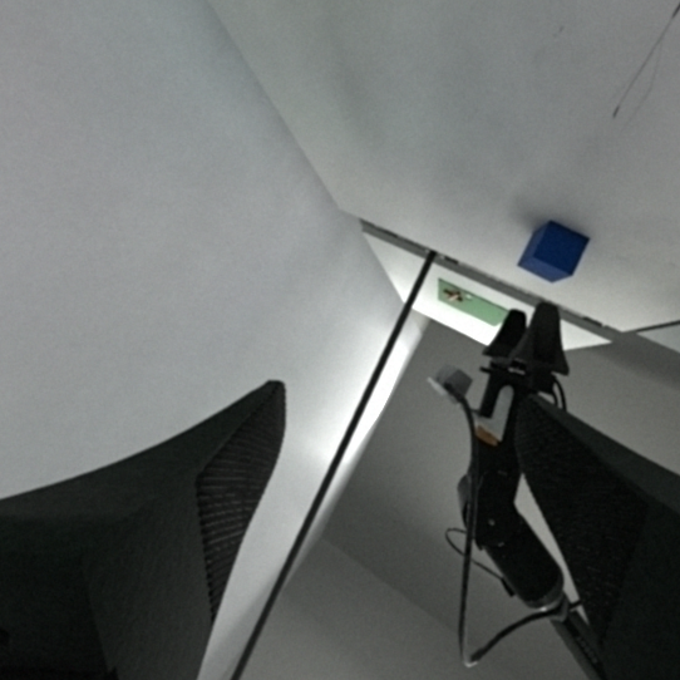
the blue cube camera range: 38 cm.
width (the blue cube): 6 cm.
